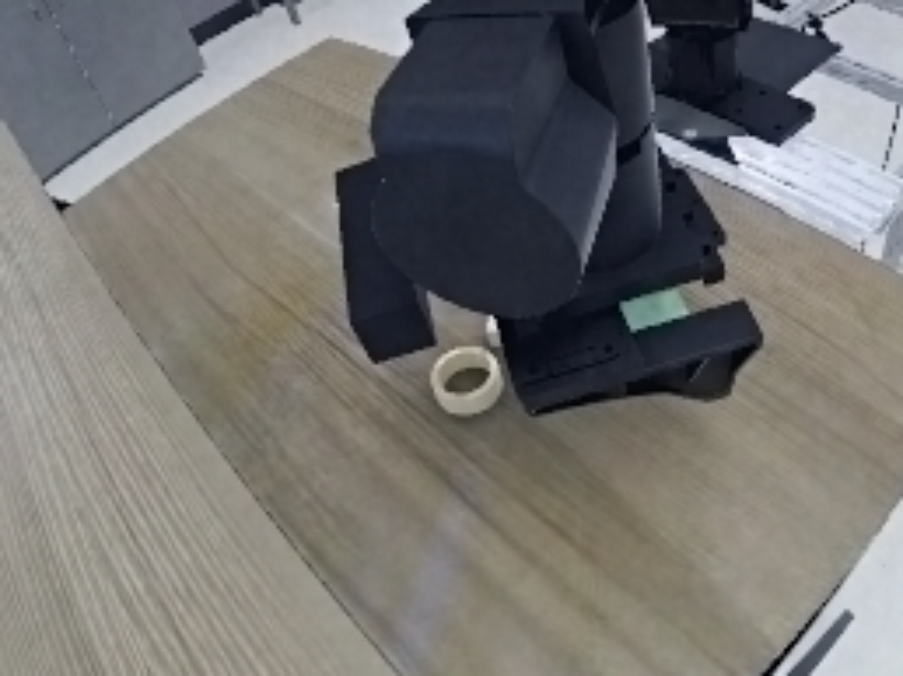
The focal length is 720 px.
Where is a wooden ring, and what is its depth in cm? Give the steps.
Pixel: (470, 401)
Opposite edges: (434, 391), (500, 369)
Span in the image = √((500 - 434)² + (391 - 369)²) = 70 px
Actual span ≈ 4.1 cm
Distance from the camera = focal length · actual span / span in the image = 720 · 4.1 / 70 = 42.2 cm
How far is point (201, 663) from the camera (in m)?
0.217
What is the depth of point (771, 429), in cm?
36.5
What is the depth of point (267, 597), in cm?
22.7
